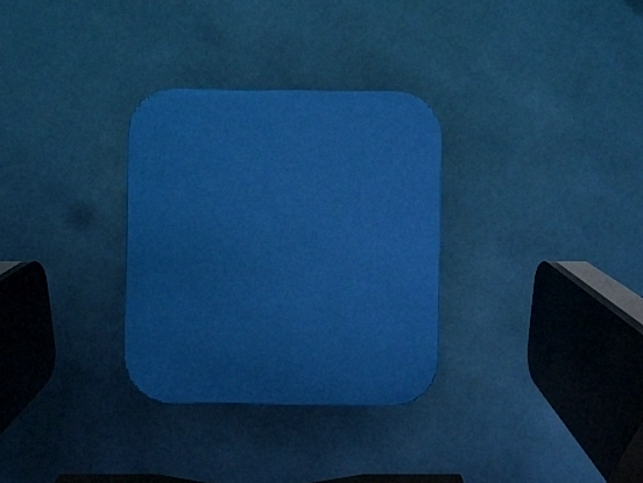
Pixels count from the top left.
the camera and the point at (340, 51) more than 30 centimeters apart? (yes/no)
no
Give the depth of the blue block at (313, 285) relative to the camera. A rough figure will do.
approximately 12 centimeters
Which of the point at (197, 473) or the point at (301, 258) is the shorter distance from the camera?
the point at (301, 258)
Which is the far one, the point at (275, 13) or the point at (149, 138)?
the point at (275, 13)
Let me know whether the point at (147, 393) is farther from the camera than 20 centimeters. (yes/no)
no
